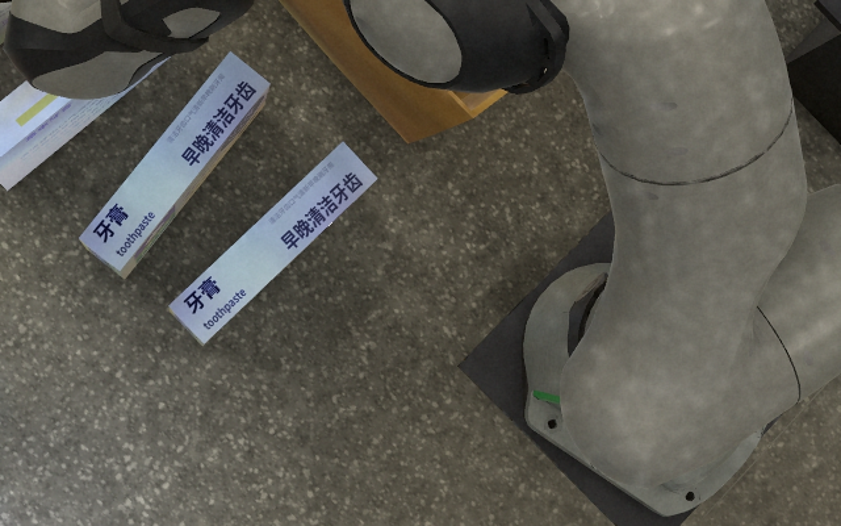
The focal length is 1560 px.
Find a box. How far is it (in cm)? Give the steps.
Location: (193, 307)
Edge pixels: (184, 327), (361, 160)
Apparent span = √((361 − 184)² + (327 − 160)²) = 243 px
Physical span ≈ 23.1 cm
Depth = focal length × physical span / apparent span = 1560 × 23.1 / 243 = 148.3 cm
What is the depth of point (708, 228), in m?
0.846
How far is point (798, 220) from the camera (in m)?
0.875
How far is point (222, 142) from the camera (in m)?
1.481
